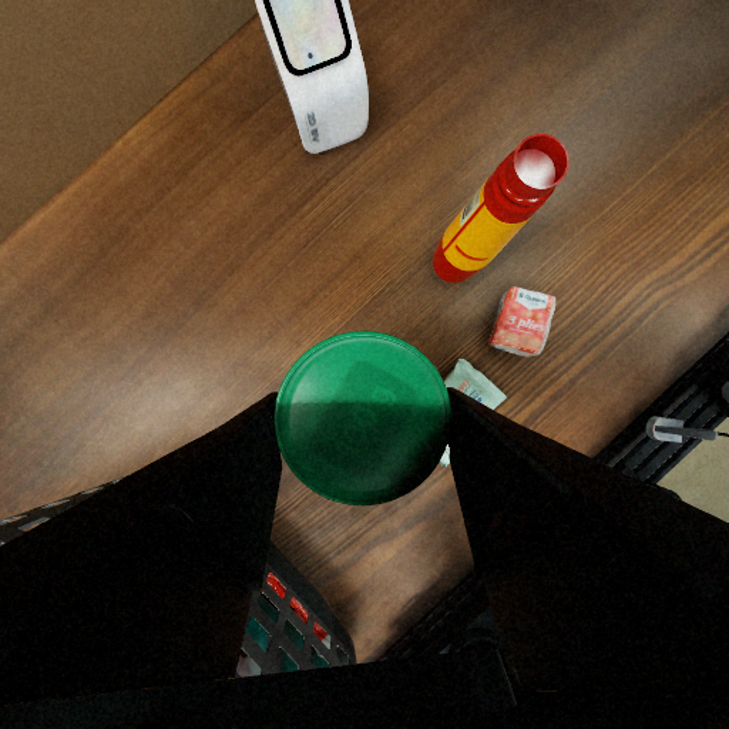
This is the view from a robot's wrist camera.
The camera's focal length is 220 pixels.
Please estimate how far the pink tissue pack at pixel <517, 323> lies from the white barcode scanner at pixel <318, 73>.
about 35.0 centimetres
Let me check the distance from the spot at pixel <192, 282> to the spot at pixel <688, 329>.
about 66.5 centimetres
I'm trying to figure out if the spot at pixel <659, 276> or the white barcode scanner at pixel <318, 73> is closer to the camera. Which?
the white barcode scanner at pixel <318, 73>
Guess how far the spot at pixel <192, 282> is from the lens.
about 29.4 centimetres
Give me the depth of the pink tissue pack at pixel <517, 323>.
about 26.7 centimetres
